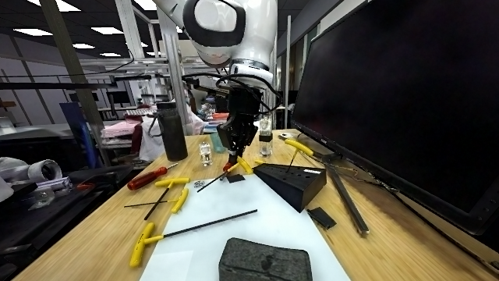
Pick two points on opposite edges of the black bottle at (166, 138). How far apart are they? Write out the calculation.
Physical span ~ 20.9 cm
Edge pixels: (161, 109), (171, 161)
Span in the image = sqrt((171 - 161)**2 + (161 - 109)**2) = 53 px
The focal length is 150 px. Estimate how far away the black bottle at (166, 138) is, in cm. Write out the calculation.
Depth = focal length * physical span / span in the image = 150 * 20.9 / 53 = 59.2 cm
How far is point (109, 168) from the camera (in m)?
0.619
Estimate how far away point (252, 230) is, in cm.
28.1
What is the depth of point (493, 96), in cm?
18.8
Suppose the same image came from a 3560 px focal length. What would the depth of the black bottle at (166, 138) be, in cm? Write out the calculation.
Depth = focal length * physical span / span in the image = 3560 * 20.9 / 53 = 1403.8 cm
